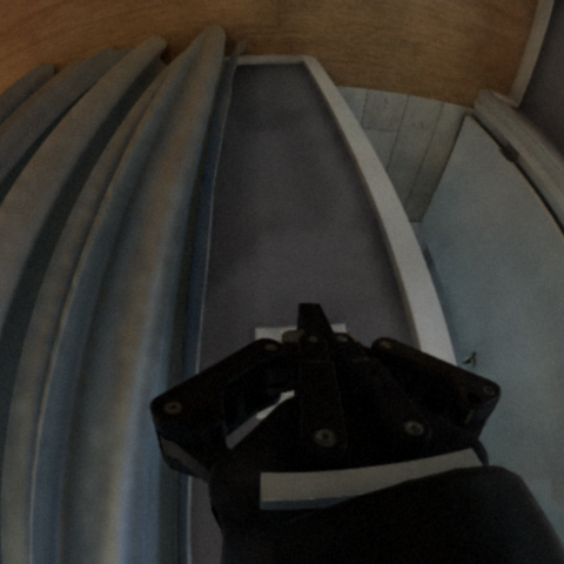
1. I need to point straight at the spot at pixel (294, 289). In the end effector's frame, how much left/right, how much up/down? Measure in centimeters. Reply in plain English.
To center the spot at pixel (294, 289) on the tool axis, the gripper moves 2.5 centimetres to the right and 7.0 centimetres down.
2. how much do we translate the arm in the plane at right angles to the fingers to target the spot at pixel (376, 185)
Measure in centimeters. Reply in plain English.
To point right at the spot at pixel (376, 185), I need to shift 19.4 centimetres to the right and 7.4 centimetres up.
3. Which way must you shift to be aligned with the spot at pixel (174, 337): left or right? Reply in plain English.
To bring the tool in line with the spot at pixel (174, 337), nudge it left.
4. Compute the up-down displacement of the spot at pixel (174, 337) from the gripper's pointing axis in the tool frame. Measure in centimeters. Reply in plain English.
On the wrist cam picture, the spot at pixel (174, 337) is away from where the fingers aim, vertically, by 8.8 centimetres down.
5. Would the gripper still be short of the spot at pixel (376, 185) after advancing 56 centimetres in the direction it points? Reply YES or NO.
NO
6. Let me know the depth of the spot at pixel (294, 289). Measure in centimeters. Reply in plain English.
The range from the camera to the spot at pixel (294, 289) is 40.9 centimetres.
